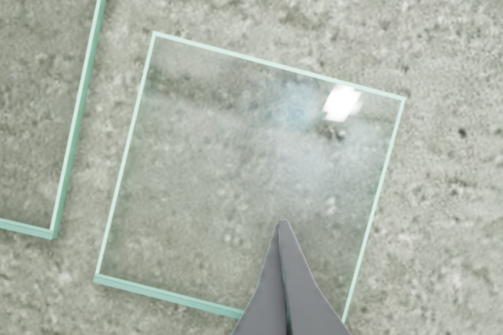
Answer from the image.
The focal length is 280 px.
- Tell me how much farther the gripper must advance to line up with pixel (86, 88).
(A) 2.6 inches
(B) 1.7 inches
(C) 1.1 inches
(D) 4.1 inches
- (B) 1.7 inches
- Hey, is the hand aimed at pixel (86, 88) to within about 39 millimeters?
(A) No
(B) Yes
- (A) No
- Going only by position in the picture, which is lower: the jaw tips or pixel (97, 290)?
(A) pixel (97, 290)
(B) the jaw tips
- (A) pixel (97, 290)
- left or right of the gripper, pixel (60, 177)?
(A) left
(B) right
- (A) left
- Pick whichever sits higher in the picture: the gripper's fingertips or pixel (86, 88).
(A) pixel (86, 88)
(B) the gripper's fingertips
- (A) pixel (86, 88)
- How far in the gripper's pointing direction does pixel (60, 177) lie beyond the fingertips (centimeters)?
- 1.8 centimeters
